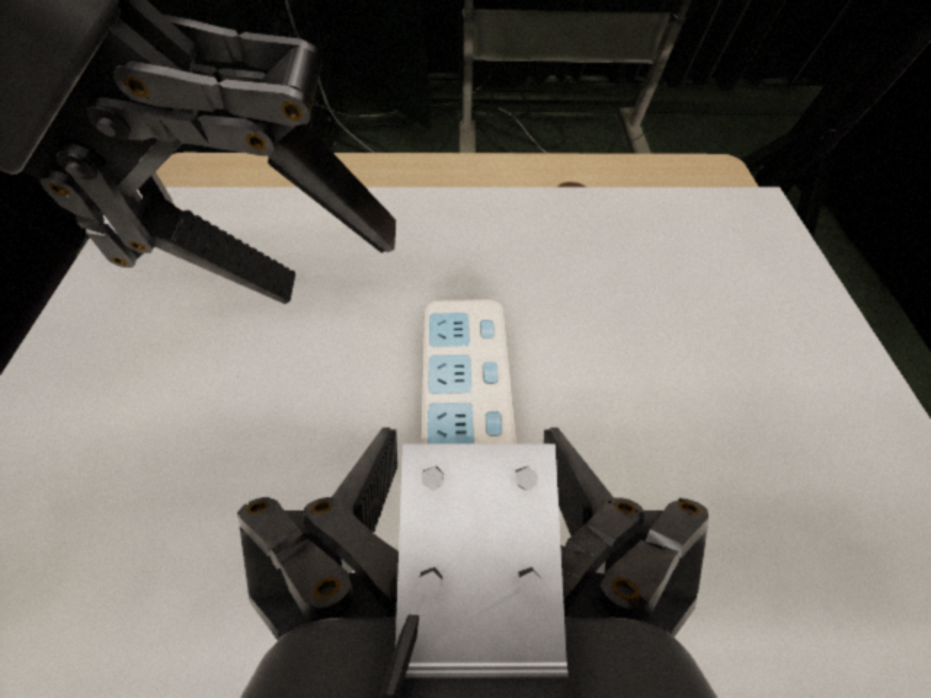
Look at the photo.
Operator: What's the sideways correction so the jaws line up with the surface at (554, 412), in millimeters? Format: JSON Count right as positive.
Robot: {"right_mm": 73}
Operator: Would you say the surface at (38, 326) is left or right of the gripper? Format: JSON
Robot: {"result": "left"}
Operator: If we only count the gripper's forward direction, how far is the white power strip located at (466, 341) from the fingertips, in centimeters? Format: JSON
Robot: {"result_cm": 11.9}
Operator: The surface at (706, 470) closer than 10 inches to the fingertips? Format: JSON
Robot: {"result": true}
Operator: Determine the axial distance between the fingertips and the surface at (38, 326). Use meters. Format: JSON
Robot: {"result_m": 0.156}
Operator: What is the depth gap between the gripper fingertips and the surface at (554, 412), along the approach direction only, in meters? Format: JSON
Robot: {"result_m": 0.109}
